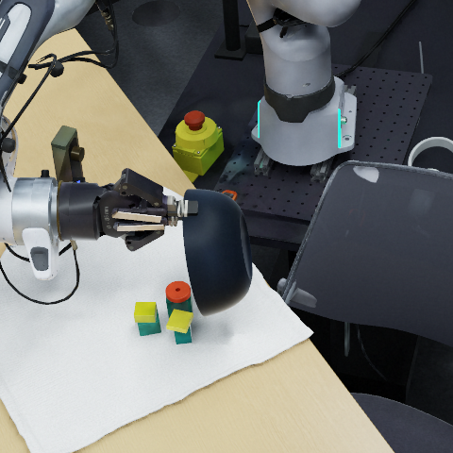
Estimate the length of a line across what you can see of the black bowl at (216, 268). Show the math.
Actual span ≈ 15.8 cm
Edges: (210, 189), (225, 310)
Apparent span = √((225 - 210)² + (310 - 189)²) = 122 px
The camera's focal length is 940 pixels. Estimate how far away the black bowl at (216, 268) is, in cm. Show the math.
Depth = focal length · actual span / apparent span = 940 · 15.8 / 122 = 121.7 cm
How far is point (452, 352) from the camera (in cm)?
249.2
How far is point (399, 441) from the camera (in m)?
1.427
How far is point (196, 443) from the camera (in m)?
1.214
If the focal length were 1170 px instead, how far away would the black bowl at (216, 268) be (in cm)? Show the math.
Depth = focal length · actual span / apparent span = 1170 · 15.8 / 122 = 151.5 cm
